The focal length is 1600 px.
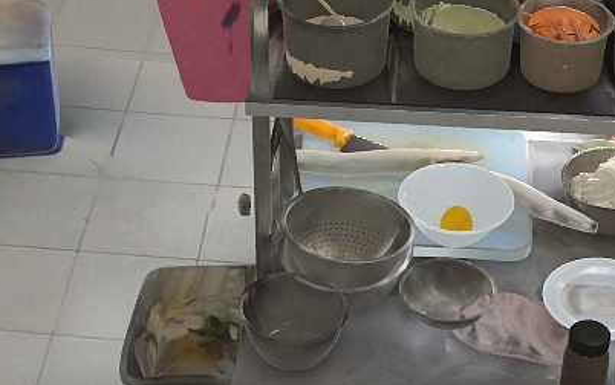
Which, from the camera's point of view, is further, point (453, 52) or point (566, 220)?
point (566, 220)

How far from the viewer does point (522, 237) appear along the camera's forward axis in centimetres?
267.1

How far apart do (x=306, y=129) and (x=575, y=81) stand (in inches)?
28.38

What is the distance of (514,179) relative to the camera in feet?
8.952

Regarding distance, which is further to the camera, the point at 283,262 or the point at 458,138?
the point at 458,138

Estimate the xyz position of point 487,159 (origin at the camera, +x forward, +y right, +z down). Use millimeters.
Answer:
(2843, 319, -58)

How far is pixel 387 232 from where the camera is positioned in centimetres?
262.5

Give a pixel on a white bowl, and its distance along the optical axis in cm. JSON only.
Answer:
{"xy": [426, 185], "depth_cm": 269.8}

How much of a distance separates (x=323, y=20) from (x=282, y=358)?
51.4cm

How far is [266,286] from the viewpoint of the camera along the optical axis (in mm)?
2506

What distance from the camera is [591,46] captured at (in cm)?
225.3

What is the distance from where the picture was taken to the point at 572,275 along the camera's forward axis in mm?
2613

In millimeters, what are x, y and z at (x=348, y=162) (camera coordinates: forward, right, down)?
(2781, 71, -52)

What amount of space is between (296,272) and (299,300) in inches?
1.83

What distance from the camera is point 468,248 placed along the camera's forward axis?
265.2 centimetres

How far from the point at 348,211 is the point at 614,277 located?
447 mm

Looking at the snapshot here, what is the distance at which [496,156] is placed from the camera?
2.850 meters
